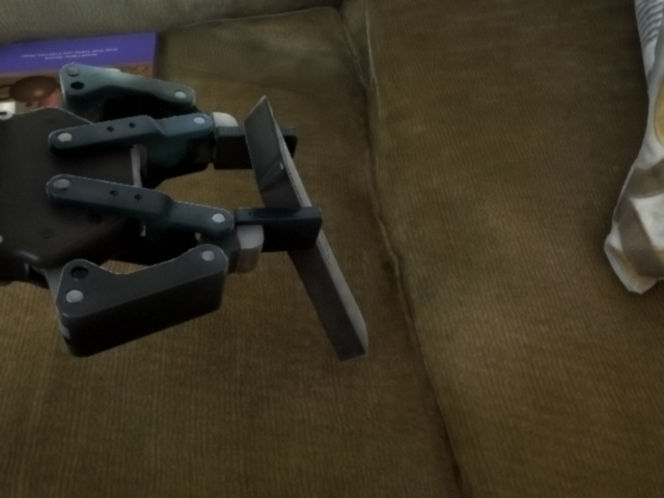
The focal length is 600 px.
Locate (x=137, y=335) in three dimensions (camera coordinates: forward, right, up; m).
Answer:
(0.219, -0.071, -0.032)

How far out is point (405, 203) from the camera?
486mm

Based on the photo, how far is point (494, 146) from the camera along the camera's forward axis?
501 mm

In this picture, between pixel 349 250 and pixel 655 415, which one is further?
pixel 349 250

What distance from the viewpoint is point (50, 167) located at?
0.232 meters

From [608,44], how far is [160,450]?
523 mm

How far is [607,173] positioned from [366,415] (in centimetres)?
27.7

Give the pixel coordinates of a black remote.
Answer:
(323, 283)

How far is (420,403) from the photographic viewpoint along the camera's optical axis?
1.350 feet

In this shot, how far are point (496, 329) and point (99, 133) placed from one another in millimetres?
288

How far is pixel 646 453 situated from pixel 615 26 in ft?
1.337

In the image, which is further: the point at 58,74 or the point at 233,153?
the point at 58,74

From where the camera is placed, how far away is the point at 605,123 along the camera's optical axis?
515 millimetres

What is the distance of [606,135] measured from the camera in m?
0.508

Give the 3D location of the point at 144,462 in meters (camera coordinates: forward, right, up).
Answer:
(0.361, -0.112, -0.128)

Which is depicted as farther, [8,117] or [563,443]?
[563,443]

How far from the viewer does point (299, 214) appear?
9.75 inches

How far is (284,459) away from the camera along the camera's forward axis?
368mm
